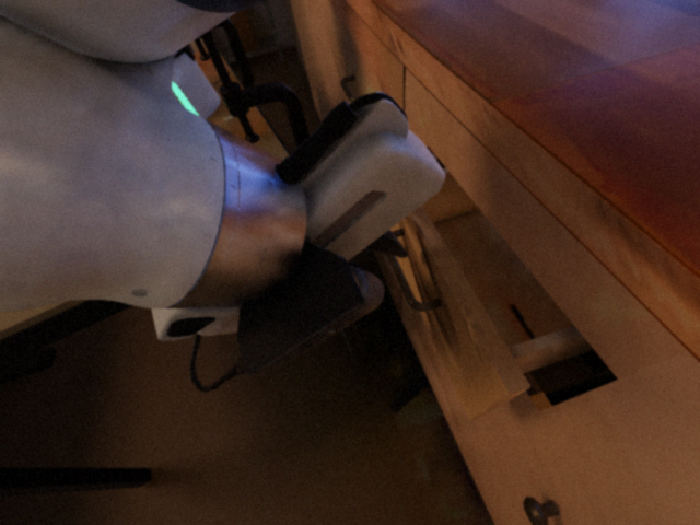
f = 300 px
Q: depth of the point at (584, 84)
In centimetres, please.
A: 23.0
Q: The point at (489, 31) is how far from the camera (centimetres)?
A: 30.1
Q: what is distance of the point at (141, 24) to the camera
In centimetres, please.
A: 8.6
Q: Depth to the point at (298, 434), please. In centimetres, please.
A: 90.5
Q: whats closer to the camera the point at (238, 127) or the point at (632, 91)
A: point at (632, 91)
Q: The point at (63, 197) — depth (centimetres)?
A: 7.7
